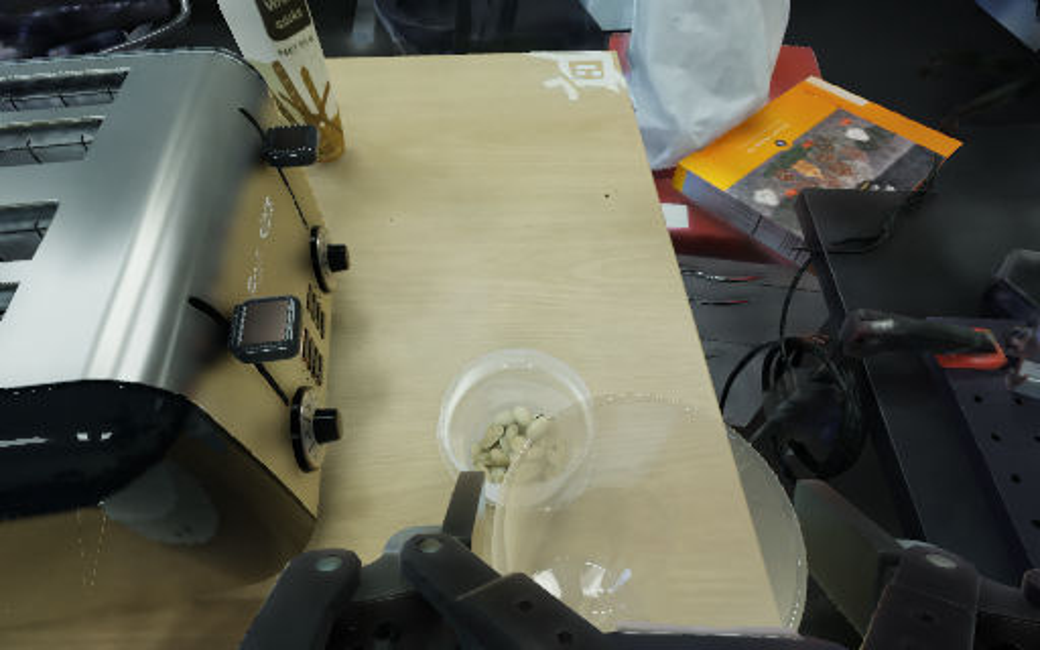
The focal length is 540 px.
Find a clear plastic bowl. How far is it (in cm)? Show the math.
Pixel: (516, 374)
Endpoints: (436, 438), (560, 361)
Size in the image = sqrt((560 - 436)^2 + (438 - 361)^2) = 146 px
Physical size: about 8.6 cm
Distance from the camera = focal length * physical size / size in the image = 540 * 8.6 / 146 = 31.8 cm
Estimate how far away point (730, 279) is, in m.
0.782
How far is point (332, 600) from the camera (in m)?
0.092
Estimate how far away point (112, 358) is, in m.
0.195
